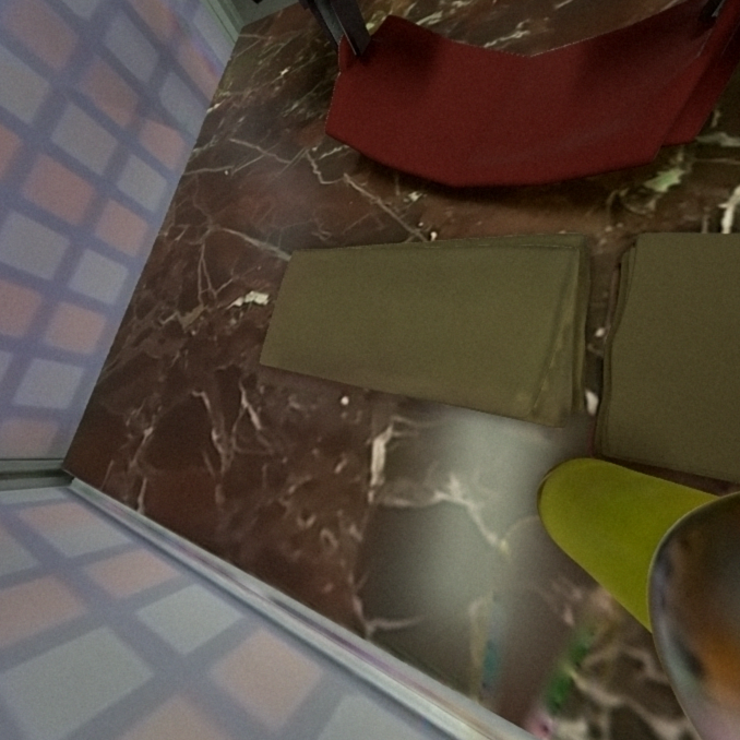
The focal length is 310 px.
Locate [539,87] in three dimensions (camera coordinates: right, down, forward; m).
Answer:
(0.125, -0.207, 0.218)

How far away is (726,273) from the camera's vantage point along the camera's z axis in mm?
168

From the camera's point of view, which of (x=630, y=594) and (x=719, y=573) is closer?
(x=719, y=573)

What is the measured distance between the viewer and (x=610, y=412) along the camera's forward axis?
0.172 metres

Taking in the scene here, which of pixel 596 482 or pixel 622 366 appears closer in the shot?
pixel 596 482

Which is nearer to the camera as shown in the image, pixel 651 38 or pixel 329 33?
pixel 651 38

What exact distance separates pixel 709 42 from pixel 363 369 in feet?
0.785

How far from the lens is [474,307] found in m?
0.212

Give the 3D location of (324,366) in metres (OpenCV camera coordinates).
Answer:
(-0.036, -0.004, 0.249)

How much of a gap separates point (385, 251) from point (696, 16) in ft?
0.671

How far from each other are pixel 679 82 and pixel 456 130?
0.439 ft

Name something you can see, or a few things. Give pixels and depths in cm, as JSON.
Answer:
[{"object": "red folded napkin", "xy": [637, 79], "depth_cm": 17.0}, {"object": "olive green napkin", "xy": [584, 274], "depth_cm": 19.8}]

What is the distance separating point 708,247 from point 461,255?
0.451ft

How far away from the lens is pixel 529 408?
0.185 metres

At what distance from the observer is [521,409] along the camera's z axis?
0.612ft

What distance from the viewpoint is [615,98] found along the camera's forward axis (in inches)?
6.99

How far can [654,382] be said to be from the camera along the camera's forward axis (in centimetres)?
16.8

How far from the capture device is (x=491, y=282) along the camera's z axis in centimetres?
21.0
